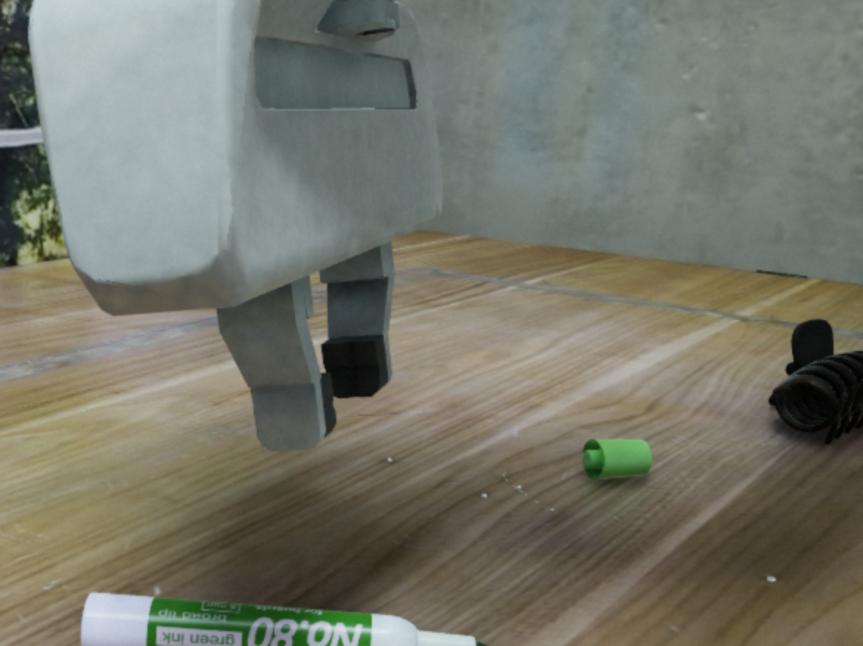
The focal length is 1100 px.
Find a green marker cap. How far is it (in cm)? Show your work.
Pixel: (627, 462)
Endpoints: (582, 459), (652, 459)
Span in pixels = 652 - 582 = 70 px
Actual span: about 2.9 cm
Distance from the camera = focal length * actual span / span in pixels = 1100 * 2.9 / 70 = 45.6 cm
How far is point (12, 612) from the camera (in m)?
0.34
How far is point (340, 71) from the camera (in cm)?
29.7
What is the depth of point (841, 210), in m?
0.96
